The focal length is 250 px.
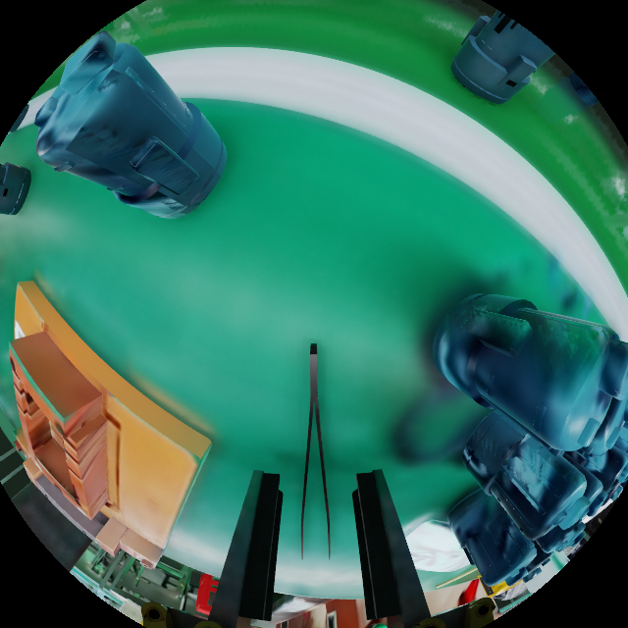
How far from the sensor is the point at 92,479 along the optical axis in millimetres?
81

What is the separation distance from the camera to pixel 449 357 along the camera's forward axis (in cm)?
8.2

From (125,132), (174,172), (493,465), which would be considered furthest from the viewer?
(493,465)

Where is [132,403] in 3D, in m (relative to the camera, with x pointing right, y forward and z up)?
(-0.091, 0.094, -0.045)

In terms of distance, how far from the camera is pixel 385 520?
6.7 cm

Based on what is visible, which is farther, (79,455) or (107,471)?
(107,471)

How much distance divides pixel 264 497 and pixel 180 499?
0.223ft

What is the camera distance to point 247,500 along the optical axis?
0.08m

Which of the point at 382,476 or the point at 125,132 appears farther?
the point at 382,476

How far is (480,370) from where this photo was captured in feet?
0.22

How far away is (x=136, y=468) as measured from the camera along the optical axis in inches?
3.77

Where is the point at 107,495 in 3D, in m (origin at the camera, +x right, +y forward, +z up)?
(-0.161, 0.103, -0.141)

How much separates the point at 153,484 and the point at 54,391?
7.7cm

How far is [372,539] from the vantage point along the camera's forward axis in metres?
0.06

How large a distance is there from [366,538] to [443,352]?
78mm

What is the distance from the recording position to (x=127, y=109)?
0.03 metres
